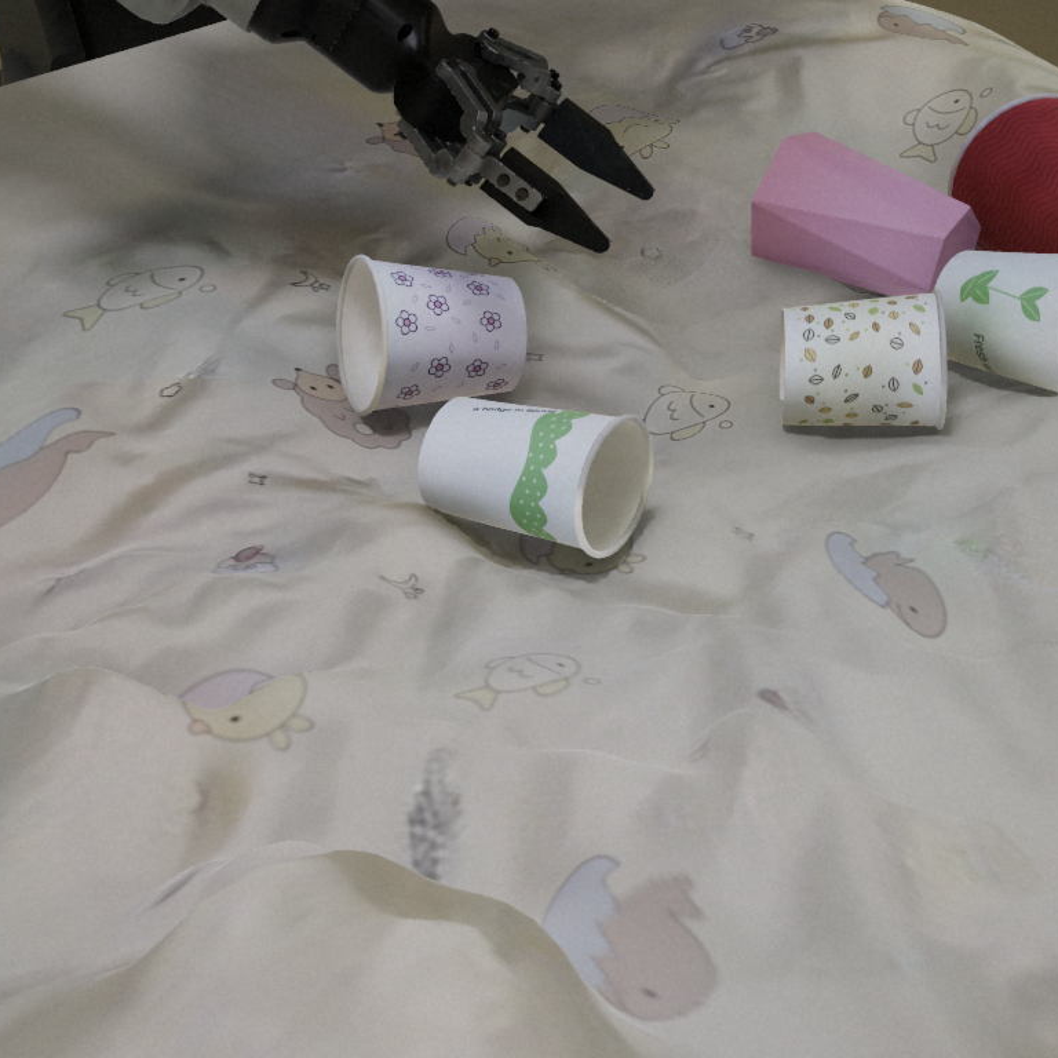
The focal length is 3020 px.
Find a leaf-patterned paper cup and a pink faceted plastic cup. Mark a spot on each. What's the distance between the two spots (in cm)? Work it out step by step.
Leaf-patterned paper cup: at (867, 343), depth ≈ 134.6 cm
Pink faceted plastic cup: at (863, 243), depth ≈ 147.2 cm
Offset in the image plane ≈ 5.8 cm
Depth offset = 147.2 − 134.6 = 12.6 cm
Distance = √(offset in the image plane² + depth offset²) = √(5.8² + 12.6²) = 13.9 cm
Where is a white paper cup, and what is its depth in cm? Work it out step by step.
Position in the image: (491, 444)
Opposite edges: (418, 465), (650, 490)
Apparent size = √((650 − 418)² + (490 − 465)²) = 233 px
Actual size ≈ 10.0 cm
Depth = focal length × actual size ÷ apparent size = 3020 × 10.0 ÷ 233 = 129.6 cm
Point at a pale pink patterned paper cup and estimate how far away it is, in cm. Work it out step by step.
Position in the image: (452, 334)
Opposite edges: (431, 267), (431, 401)
Apparent size = 401 − 267 = 134 px
Actual size ≈ 6.1 cm
Depth = focal length × actual size ÷ apparent size = 3020 × 6.1 ÷ 134 = 137.5 cm
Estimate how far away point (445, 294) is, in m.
1.362
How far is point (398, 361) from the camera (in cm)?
134.8
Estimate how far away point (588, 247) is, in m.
1.312
